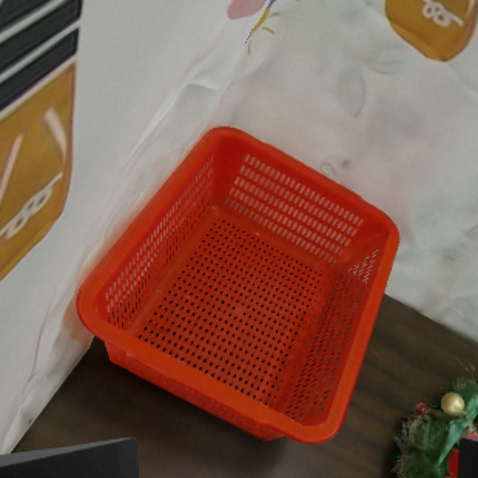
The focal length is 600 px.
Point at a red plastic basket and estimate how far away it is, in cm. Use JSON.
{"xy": [270, 423], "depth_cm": 51.1}
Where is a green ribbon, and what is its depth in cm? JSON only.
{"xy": [455, 432], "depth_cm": 64.5}
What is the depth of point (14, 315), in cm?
33.9
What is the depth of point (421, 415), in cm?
66.6
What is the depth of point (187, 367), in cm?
50.9
